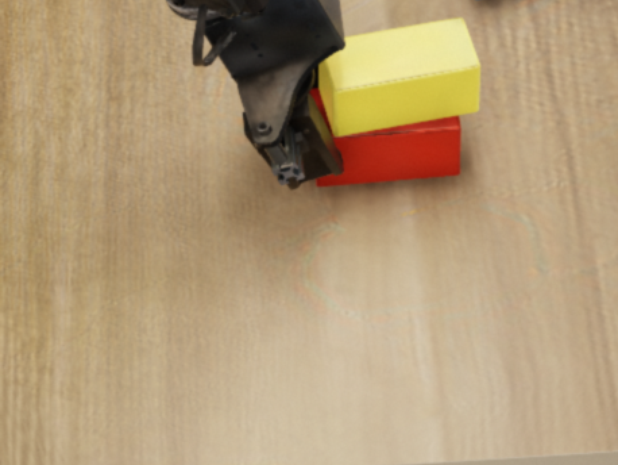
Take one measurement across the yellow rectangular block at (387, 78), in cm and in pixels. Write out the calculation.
Actual size ≈ 6.6 cm
Edge pixels: (319, 90), (478, 62)
Size in pixels = sqrt((478 - 319)^2 + (90 - 62)^2) = 161 px
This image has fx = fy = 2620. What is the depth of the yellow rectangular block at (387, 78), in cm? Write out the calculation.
Distance from the camera = focal length * actual size / size in pixels = 2620 * 6.6 / 161 = 107.4 cm
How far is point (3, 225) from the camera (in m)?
1.077
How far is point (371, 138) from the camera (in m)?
1.069
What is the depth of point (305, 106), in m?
1.031
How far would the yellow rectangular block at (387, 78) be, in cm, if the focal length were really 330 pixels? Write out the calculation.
Distance from the camera = focal length * actual size / size in pixels = 330 * 6.6 / 161 = 13.5 cm
